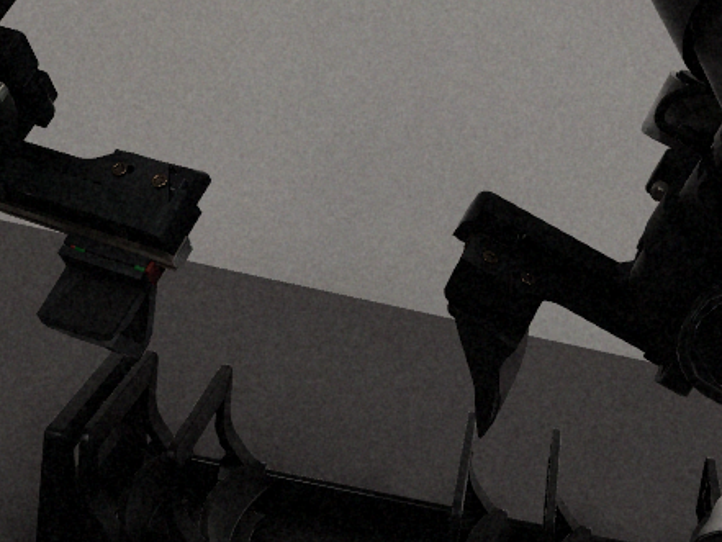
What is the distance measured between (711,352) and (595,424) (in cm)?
46.7

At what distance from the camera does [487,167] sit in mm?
1010

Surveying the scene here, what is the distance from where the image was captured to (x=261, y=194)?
1.057 metres

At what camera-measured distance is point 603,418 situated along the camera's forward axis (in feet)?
3.036

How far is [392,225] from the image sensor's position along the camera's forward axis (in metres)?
1.040

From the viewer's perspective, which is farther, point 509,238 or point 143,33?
point 143,33

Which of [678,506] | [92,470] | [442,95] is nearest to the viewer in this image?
[92,470]

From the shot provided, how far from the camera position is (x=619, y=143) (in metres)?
0.983

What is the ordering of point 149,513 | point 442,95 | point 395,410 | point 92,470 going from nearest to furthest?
1. point 92,470
2. point 149,513
3. point 395,410
4. point 442,95

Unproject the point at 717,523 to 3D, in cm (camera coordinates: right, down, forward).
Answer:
(12.5, 8.9, 52.3)

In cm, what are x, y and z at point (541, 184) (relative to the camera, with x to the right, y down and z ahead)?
(12.2, -5.9, 100.5)

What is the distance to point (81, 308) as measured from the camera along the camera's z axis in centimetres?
43.5

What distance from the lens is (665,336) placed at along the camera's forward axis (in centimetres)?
46.1

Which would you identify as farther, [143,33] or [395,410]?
[143,33]

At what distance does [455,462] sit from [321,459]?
0.255 feet

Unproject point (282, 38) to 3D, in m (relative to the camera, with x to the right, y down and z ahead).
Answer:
(-0.054, -0.159, 1.017)

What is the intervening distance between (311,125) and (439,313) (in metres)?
0.160

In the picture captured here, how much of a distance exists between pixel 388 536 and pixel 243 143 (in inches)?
15.24

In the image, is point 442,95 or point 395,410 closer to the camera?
point 395,410

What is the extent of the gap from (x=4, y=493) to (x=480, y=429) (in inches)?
12.02

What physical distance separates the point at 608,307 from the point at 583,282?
11 mm

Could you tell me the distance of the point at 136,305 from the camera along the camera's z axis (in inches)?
17.03

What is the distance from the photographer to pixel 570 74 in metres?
0.976
